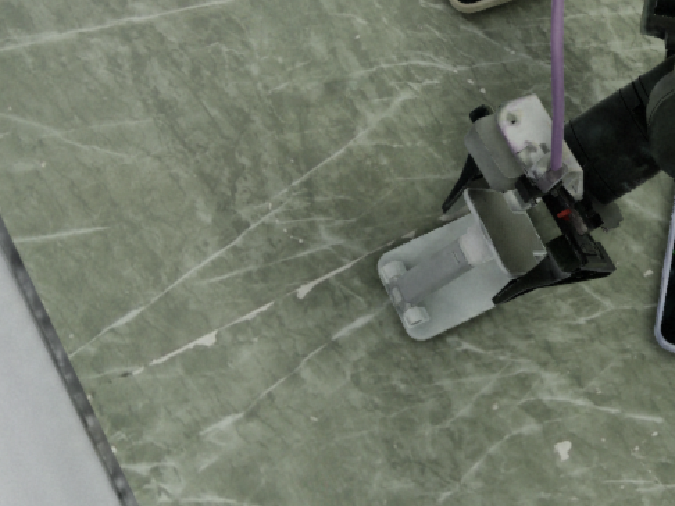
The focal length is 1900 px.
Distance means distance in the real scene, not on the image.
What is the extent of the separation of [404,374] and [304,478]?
0.321 ft

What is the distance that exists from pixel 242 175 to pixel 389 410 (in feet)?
0.65

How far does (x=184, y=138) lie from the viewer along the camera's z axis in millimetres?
1343

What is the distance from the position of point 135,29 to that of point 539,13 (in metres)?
0.29

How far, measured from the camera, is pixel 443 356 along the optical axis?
129.5 centimetres

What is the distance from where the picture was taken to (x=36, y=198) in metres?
1.34

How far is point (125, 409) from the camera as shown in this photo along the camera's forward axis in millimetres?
1295

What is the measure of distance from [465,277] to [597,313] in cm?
9.4

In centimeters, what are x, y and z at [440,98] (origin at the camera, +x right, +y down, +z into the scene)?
(7.3, -11.0, 134.3)

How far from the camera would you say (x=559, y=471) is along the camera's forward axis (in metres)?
1.27

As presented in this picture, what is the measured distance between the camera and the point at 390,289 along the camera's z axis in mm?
1297

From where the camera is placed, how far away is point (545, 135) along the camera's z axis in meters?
1.10

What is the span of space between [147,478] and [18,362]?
215 mm

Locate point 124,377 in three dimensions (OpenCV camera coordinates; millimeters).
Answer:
(-146, 85, 1300)

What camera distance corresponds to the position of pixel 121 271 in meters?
1.32

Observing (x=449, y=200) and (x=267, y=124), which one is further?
(x=267, y=124)

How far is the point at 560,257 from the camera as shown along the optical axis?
1.14m

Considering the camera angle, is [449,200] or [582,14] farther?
[582,14]

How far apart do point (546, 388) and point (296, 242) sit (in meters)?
0.20

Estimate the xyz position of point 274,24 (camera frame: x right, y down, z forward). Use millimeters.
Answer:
(-45, -164, 1362)
